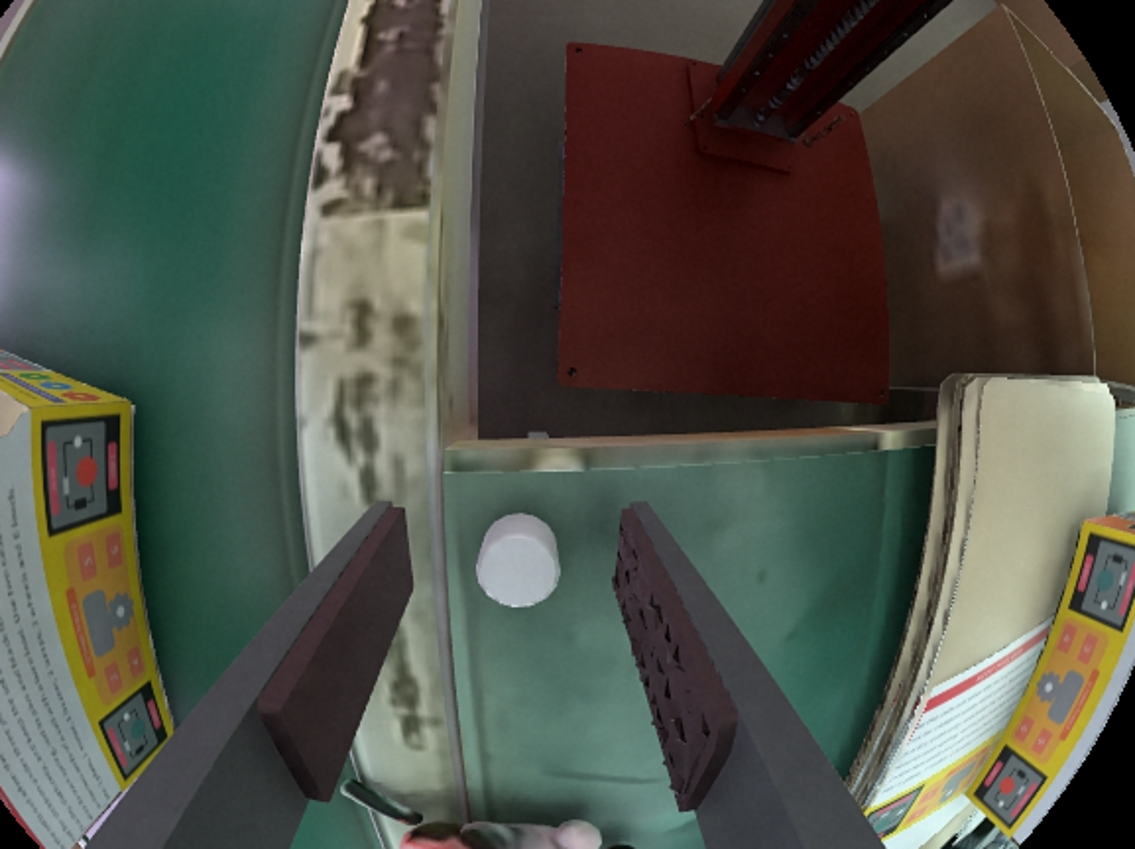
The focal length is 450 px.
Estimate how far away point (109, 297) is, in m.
0.11
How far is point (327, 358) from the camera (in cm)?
10.0
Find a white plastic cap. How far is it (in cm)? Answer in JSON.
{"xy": [516, 561], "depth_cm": 8.6}
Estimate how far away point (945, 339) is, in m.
0.58
